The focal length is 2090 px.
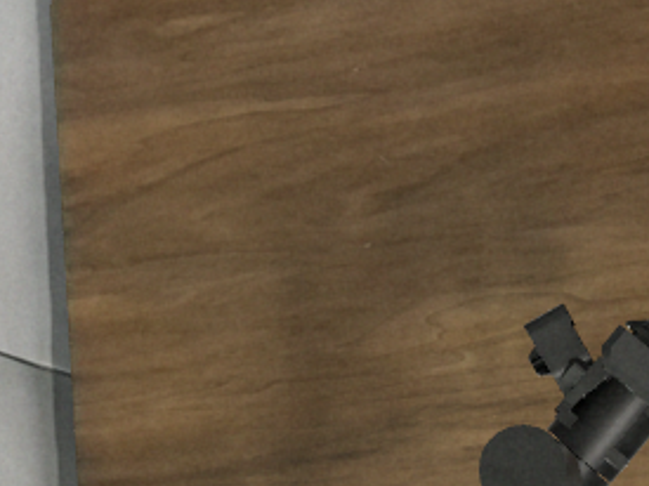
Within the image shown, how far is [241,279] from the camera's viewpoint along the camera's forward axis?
1.893 m

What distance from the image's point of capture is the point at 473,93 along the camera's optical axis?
6.111ft

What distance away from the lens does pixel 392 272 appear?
6.073 feet

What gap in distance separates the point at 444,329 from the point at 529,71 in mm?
240

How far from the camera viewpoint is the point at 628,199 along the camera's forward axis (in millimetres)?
1800

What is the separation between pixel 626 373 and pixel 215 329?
0.626 metres

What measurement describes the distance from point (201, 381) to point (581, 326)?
34.8 cm

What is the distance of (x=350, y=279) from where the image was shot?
186.2 cm

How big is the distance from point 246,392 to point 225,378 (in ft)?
0.081

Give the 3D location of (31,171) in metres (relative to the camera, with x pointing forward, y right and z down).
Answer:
(2.025, -0.283, -0.069)

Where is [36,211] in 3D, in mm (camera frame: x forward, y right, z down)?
(2021, -278, -31)

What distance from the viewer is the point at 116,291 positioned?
192.8 cm

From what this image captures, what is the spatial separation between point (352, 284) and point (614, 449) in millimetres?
501

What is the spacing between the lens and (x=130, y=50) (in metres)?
1.975

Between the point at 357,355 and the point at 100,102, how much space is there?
357mm

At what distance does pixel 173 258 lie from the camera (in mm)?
1918

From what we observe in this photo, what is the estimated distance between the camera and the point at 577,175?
71.58 inches

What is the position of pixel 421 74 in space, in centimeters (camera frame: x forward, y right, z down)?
(188.1, 8.7, -15.1)
